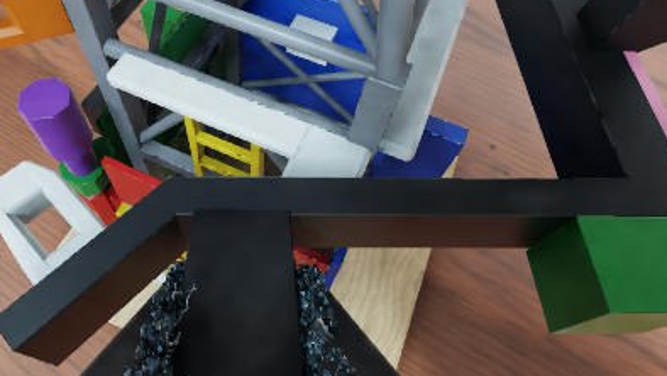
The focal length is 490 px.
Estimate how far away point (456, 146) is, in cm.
18.0
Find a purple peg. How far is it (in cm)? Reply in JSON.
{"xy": [55, 116], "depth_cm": 14.3}
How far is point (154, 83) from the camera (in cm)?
13.0
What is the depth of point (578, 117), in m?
0.111
